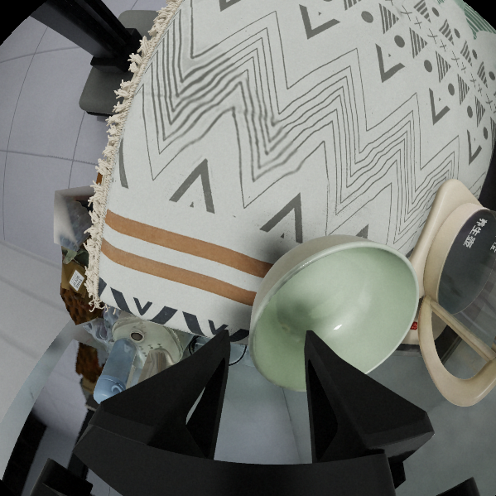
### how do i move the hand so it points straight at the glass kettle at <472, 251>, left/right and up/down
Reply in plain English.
Needs 19.1 cm to the right and 3.3 cm up to point at the glass kettle at <472, 251>.

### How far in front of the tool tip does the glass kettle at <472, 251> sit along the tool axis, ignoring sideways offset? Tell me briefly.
About 6.3 cm.

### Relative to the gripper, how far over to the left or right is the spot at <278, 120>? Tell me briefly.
About 0.5 cm to the right.

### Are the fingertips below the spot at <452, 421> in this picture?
Nope.

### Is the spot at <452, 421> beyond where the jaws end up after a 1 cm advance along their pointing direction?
yep

